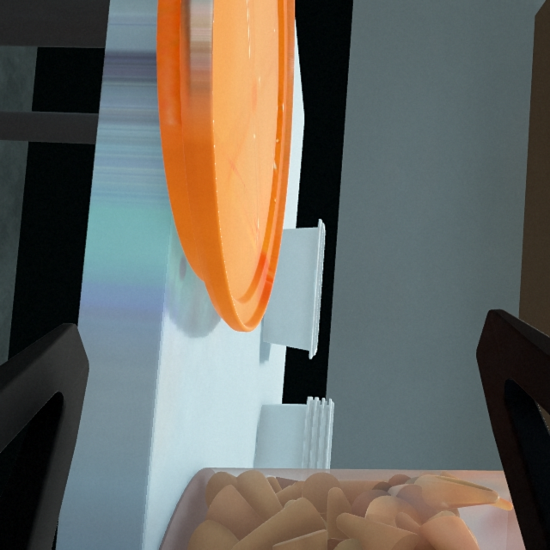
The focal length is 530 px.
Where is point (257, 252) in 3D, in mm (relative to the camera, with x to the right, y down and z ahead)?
(-9, -12, 276)

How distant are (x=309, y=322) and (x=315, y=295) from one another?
0.022 meters

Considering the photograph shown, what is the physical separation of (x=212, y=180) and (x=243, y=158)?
3.28 inches

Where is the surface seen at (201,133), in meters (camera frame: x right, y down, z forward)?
(-0.019, -0.036, 0.136)

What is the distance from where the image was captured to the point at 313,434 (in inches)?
16.54

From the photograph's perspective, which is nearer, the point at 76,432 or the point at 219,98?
the point at 76,432

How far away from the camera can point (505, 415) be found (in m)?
0.105

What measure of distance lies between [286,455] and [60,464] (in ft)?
1.118

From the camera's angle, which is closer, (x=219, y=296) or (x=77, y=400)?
(x=77, y=400)

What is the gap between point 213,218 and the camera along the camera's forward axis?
14.8 centimetres

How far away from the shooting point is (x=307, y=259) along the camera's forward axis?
416mm

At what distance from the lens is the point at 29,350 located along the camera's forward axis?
0.331 feet

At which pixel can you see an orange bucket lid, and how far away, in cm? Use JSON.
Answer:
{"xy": [228, 125], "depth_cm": 18.8}

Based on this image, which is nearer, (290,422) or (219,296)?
(219,296)

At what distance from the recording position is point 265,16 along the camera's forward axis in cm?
25.0

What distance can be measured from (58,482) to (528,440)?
9.2 cm

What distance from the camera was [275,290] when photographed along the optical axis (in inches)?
16.52

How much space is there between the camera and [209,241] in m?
0.154
